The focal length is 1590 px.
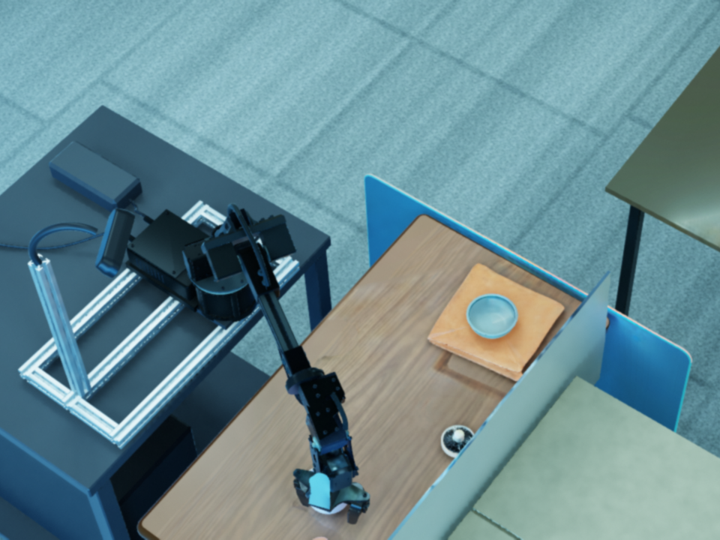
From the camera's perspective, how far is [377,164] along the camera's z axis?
3339 mm

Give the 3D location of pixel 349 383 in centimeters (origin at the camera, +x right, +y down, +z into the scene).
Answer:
(-1.4, 15.6, 218.4)

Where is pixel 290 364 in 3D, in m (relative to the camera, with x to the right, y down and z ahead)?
(-0.082, 0.112, 1.876)

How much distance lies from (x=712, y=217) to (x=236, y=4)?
1.609 m

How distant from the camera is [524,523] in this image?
201.7cm

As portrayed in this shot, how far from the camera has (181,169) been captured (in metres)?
2.471

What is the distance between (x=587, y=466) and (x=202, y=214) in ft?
2.329

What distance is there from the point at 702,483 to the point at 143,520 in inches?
28.51

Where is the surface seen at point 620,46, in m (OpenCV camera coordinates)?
(0.578, -0.495, 3.516)

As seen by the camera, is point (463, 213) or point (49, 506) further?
point (463, 213)

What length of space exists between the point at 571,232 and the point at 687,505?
124.8 centimetres

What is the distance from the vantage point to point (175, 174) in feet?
8.090

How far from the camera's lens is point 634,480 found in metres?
2.047

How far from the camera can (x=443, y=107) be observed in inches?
134.98

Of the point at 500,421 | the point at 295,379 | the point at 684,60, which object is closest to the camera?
the point at 295,379

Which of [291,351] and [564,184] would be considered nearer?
[291,351]

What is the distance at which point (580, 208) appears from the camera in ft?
10.648

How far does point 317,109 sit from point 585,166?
59.1 cm

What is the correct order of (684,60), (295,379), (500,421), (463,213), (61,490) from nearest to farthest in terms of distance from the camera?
(295,379) < (500,421) < (61,490) < (463,213) < (684,60)

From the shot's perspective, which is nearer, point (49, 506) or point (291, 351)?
point (291, 351)

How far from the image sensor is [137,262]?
2.292 m

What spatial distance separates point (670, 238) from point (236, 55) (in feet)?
3.453

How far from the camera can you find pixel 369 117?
3.420 meters
